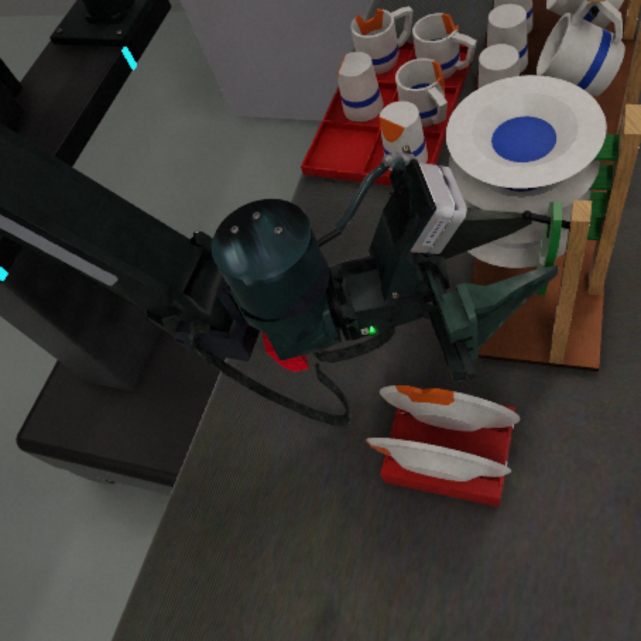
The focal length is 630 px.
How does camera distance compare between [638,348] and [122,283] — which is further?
[638,348]

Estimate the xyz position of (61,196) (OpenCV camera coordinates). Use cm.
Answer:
(-16.4, -7.8, 42.2)

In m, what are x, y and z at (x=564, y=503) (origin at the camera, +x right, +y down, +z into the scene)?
(0.209, 0.156, 0.520)

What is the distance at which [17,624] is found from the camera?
1482mm

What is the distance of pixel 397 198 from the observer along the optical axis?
0.396m

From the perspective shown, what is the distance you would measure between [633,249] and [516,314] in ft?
0.476

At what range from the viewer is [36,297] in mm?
1142

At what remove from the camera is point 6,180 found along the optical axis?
1.334 feet

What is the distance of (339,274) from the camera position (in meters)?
0.441

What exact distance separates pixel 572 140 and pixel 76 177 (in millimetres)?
347

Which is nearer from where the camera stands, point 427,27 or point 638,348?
point 638,348

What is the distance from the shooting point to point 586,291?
60.6 cm

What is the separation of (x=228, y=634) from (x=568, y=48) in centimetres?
58.1

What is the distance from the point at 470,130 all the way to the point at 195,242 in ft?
0.740

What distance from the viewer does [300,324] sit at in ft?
1.389

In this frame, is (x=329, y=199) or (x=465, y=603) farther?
(x=329, y=199)

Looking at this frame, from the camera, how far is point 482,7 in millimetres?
878
